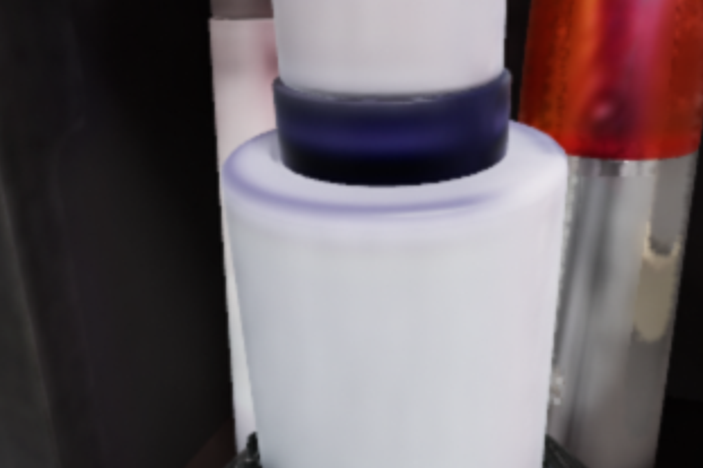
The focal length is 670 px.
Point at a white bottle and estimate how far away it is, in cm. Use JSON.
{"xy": [462, 227], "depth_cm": 5.6}
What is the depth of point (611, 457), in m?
0.145
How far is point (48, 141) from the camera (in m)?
0.115
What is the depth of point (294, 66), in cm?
6.1
